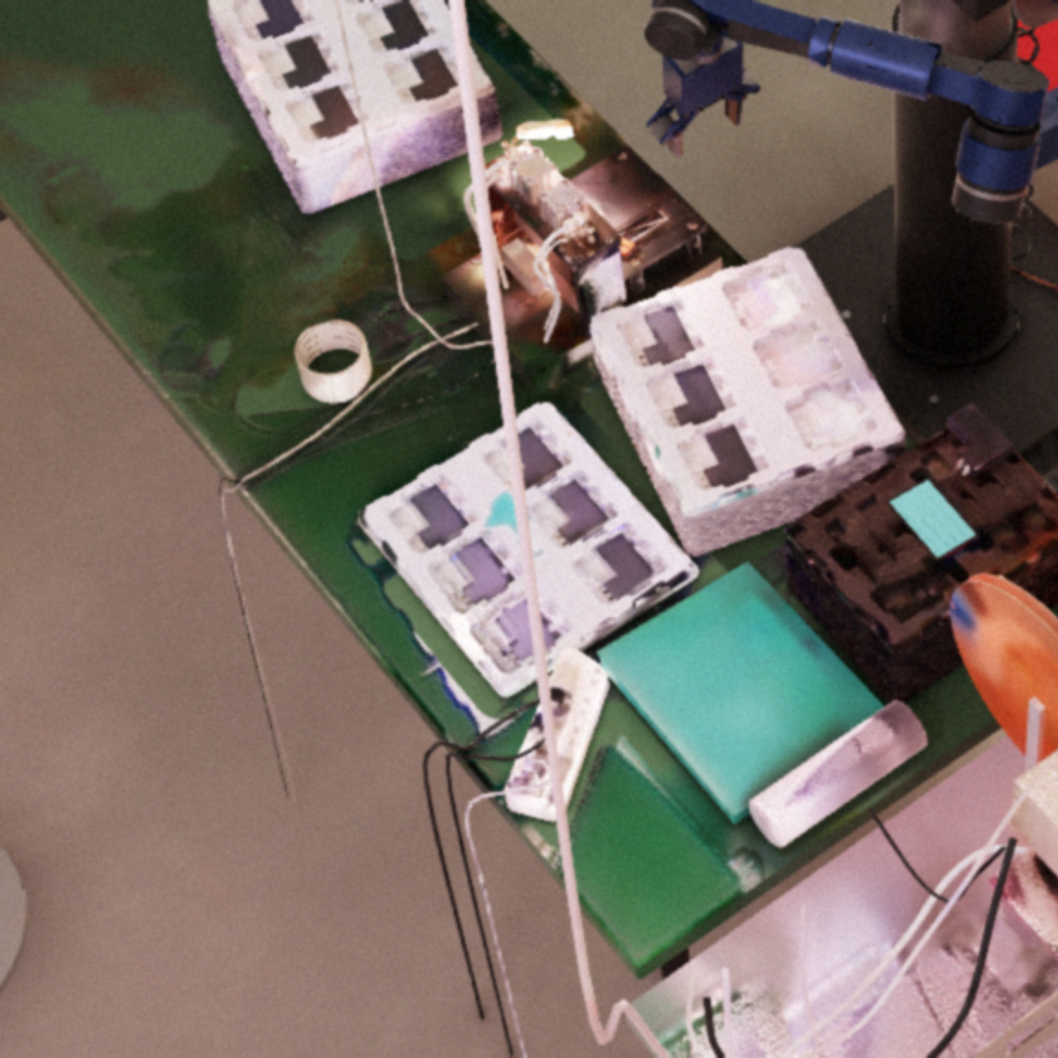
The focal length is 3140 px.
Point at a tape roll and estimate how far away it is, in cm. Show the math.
Location: (307, 348)
Opposite edges: (323, 321), (343, 402)
Size in the image = √((343 - 323)² + (402 - 321)²) = 83 px
True size ≈ 10.5 cm
Depth = focal length × true size / size in the image = 3140 × 10.5 / 83 = 397.2 cm
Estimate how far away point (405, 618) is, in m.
3.739
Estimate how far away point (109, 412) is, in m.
4.908
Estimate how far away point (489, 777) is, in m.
3.610
